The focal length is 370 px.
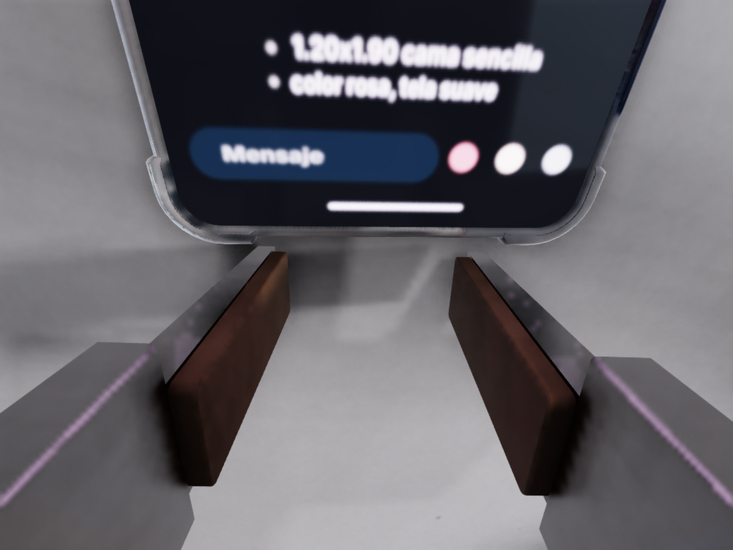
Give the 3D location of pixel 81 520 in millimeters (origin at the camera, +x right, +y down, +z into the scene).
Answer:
(-21, 18, 27)

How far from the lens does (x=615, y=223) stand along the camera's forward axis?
8.9 centimetres

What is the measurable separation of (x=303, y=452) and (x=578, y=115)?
5.11 inches

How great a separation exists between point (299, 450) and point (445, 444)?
0.054 meters

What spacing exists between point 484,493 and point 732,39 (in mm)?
167

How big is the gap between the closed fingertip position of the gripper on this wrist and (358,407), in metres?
0.055

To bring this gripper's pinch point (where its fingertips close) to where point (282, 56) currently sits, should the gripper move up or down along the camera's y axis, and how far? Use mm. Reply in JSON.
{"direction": "up", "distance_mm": 34}

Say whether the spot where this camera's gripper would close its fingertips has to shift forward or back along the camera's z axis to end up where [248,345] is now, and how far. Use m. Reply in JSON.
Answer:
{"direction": "back", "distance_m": 0.028}

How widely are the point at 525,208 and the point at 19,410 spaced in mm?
74

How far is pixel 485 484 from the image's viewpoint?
156 mm

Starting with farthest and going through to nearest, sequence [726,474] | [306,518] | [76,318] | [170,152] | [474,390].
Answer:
[306,518] > [474,390] > [76,318] > [170,152] > [726,474]

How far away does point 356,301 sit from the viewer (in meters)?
0.096

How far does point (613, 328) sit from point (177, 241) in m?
0.121

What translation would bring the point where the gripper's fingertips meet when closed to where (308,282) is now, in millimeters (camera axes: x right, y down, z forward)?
(-15, 0, 8)

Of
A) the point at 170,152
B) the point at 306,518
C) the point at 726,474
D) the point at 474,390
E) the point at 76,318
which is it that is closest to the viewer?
the point at 726,474

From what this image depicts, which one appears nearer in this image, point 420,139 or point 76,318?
point 420,139

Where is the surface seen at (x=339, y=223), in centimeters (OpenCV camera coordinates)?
(-0.5, -1.0, 6.8)

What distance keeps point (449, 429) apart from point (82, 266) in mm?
120

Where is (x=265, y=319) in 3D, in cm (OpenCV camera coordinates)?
(-1.8, 0.8, 6.5)

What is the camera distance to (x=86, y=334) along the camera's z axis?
96 mm

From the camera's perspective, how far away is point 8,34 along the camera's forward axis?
0.060 m

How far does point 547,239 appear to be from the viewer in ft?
0.239

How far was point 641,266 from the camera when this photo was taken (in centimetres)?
9.6

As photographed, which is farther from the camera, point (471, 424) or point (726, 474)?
point (471, 424)

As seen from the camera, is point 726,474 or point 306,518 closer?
point 726,474

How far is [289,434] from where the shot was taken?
0.126m

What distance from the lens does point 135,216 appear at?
7.9cm
